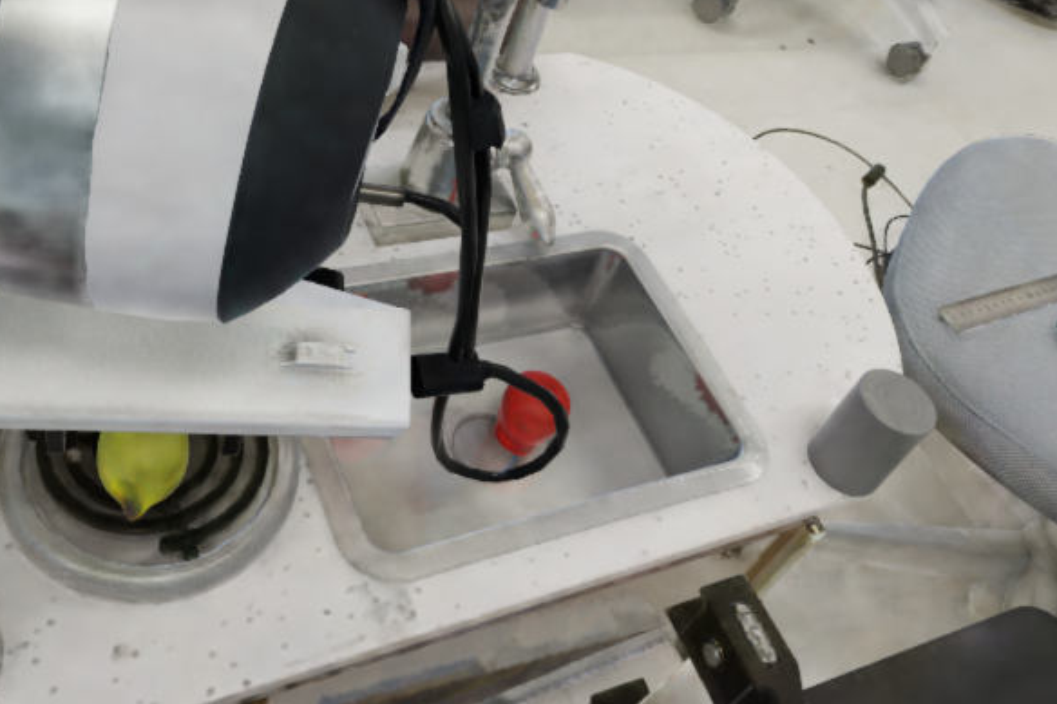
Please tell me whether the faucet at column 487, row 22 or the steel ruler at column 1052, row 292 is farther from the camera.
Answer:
I think the steel ruler.
